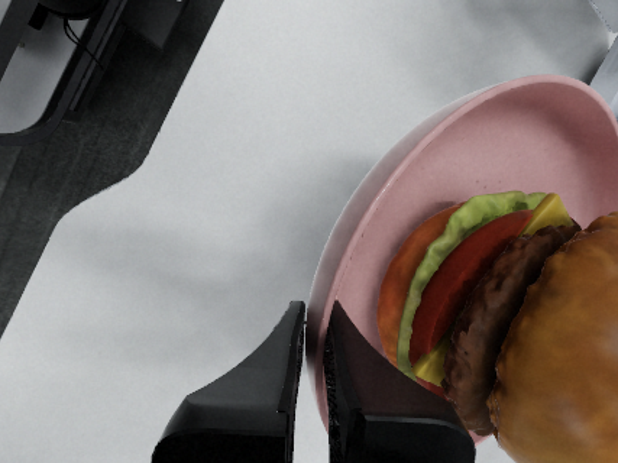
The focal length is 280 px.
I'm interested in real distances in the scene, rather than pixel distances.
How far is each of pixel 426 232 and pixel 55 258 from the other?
207 millimetres

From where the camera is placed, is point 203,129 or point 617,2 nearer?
point 203,129

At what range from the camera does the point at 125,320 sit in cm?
19.1

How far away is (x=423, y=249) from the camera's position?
12.5 cm

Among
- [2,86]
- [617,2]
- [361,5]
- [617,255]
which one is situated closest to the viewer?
[617,255]

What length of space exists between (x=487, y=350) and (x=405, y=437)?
0.212 ft

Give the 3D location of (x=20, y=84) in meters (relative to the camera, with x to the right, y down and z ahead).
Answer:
(-0.418, -0.213, 0.406)

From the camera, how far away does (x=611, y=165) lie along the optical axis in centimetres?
15.1

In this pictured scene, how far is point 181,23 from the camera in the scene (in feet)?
2.462

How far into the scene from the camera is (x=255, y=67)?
0.183m

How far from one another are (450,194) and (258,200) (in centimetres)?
12.8

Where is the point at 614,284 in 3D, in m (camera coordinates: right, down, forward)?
(0.086, 0.015, 0.078)

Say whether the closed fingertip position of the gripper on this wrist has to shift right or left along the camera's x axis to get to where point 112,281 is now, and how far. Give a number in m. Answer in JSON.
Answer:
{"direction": "left", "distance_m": 0.130}

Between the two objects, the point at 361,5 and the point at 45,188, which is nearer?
the point at 361,5

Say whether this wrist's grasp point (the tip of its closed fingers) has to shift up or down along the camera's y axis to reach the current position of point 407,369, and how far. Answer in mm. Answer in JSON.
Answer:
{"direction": "down", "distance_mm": 23}

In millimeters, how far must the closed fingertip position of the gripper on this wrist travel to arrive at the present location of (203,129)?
138

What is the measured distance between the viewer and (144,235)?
18.2 centimetres

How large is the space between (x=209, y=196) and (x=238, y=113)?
59 mm

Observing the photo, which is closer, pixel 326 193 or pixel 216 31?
pixel 216 31

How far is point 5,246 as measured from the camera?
721mm

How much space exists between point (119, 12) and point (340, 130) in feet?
1.583

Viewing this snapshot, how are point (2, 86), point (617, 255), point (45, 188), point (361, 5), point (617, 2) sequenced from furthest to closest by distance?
point (45, 188)
point (2, 86)
point (617, 2)
point (361, 5)
point (617, 255)

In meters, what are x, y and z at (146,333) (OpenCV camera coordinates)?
(-0.116, 0.073, 0.200)

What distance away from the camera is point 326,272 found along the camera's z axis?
0.320ft

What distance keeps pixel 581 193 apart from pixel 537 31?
0.224m

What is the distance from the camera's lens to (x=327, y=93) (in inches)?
8.20

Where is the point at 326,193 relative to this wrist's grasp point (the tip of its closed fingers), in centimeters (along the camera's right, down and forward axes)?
(1.2, -7.0, 10.8)
